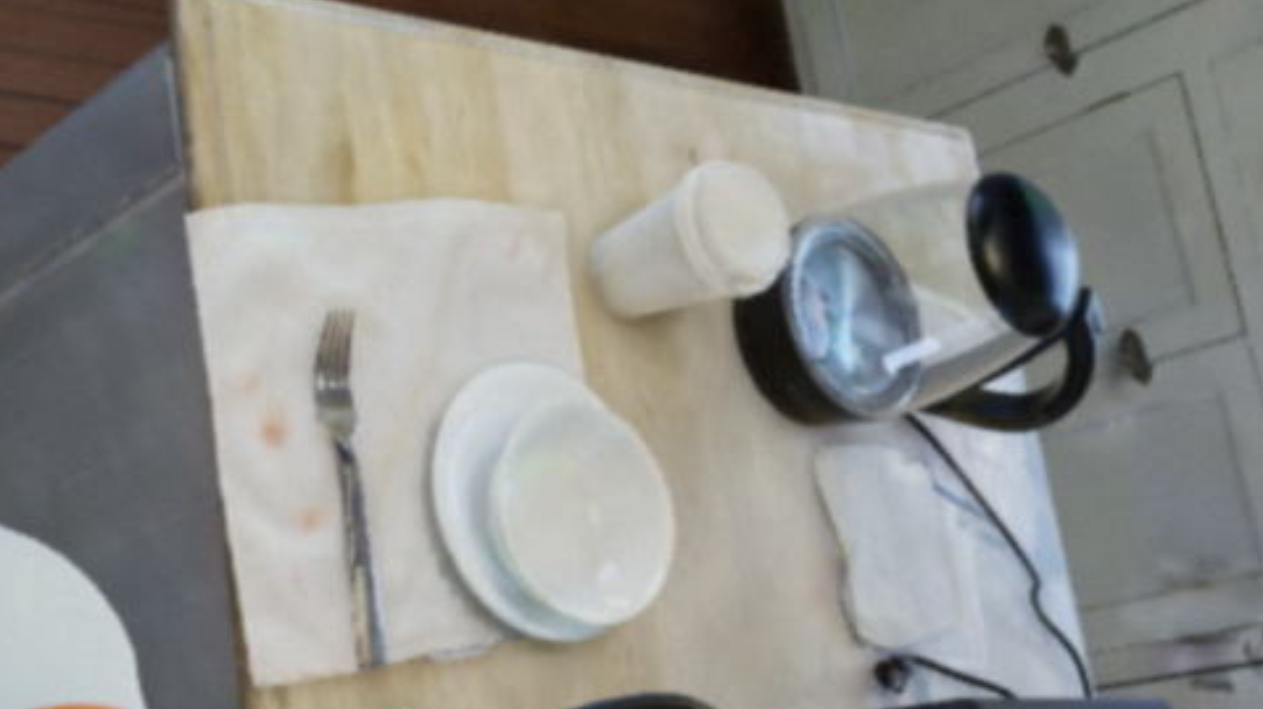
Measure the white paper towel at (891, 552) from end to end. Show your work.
Actual span ≈ 14.3 cm
Endpoints: (866, 445), (913, 640)
Apparent span = sqrt((913 - 866)^2 + (640 - 445)^2) = 201 px
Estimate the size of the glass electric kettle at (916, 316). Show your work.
Actual span ≈ 23.2 cm
Endpoints: (751, 343), (1091, 289)
Apparent span = sqrt((1091 - 751)^2 + (343 - 289)^2) = 344 px
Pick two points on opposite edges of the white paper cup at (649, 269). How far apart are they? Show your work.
Actual span ≈ 6.3 cm
Endpoints: (627, 220), (667, 308)
Apparent span = sqrt((667 - 627)^2 + (308 - 220)^2) = 97 px
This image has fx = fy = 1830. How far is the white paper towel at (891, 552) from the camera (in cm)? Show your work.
Depth = focal length * actual span / apparent span = 1830 * 14.3 / 201 = 130.2 cm
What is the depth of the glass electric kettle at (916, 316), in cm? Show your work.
Depth = focal length * actual span / apparent span = 1830 * 23.2 / 344 = 123.4 cm
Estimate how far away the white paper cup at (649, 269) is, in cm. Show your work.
Depth = focal length * actual span / apparent span = 1830 * 6.3 / 97 = 118.9 cm
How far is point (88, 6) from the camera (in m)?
2.130
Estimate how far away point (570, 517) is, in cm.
113.6
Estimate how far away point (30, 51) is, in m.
2.061
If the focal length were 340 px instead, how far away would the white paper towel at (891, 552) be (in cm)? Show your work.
Depth = focal length * actual span / apparent span = 340 * 14.3 / 201 = 24.2 cm
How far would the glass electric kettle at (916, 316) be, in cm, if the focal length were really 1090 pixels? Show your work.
Depth = focal length * actual span / apparent span = 1090 * 23.2 / 344 = 73.5 cm
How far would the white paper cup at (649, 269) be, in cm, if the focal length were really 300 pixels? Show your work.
Depth = focal length * actual span / apparent span = 300 * 6.3 / 97 = 19.5 cm
